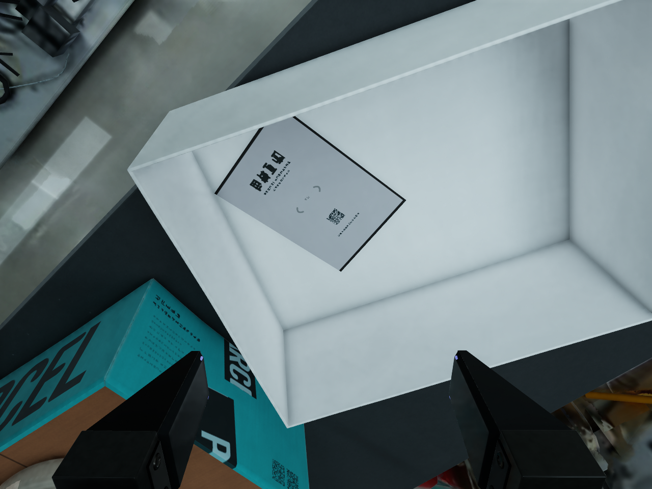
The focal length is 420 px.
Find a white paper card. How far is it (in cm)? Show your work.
Position in the image: (293, 174)
Opposite edges: (245, 148), (373, 236)
Size in pixels = √((373 − 245)² + (236 − 148)²) = 155 px
True size ≈ 16.7 cm
Depth = focal length × true size ÷ size in pixels = 420 × 16.7 ÷ 155 = 45.3 cm
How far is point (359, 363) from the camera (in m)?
0.451
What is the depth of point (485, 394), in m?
0.118
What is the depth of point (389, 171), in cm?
43.3
